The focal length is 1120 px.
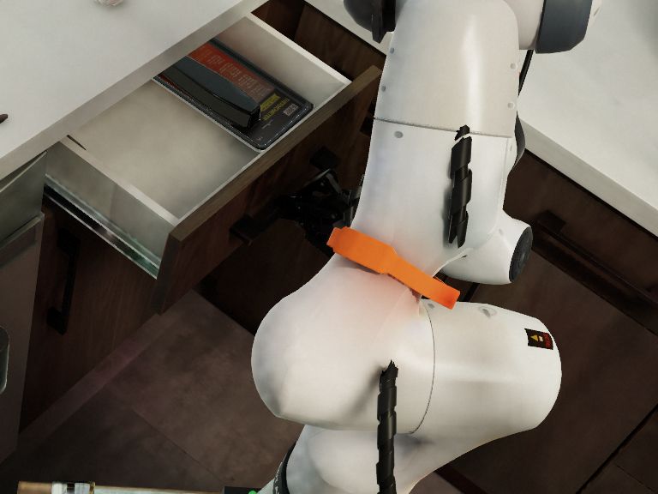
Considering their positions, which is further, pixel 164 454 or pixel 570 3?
pixel 164 454

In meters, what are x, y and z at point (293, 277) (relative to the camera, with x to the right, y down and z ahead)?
(-0.065, 0.056, 2.051)

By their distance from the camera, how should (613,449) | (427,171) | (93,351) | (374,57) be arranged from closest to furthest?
1. (427,171)
2. (374,57)
3. (613,449)
4. (93,351)

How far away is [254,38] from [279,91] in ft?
0.285

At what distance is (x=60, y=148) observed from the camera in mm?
1406

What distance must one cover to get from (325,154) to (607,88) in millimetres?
439

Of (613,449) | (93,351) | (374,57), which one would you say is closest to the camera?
(374,57)

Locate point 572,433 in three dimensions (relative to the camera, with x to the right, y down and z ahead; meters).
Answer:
(0.405, 0.309, 1.863)

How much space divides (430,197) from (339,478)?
0.272 m

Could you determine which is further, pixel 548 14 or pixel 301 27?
pixel 301 27

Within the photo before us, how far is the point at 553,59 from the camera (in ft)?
5.498

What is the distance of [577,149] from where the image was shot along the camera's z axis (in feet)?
5.107

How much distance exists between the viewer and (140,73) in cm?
143.9

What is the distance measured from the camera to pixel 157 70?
1.475m

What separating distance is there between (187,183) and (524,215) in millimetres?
504

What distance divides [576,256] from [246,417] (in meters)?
0.797

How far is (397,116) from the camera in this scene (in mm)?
843

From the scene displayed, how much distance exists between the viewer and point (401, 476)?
0.943 meters

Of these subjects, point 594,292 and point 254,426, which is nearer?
point 594,292

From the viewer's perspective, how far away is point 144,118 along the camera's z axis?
1.586 metres

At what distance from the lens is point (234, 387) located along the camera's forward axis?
2.201 metres

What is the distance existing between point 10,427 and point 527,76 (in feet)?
3.201

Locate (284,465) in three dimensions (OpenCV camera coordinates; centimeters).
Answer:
(-4.2, 20.3, 104.4)
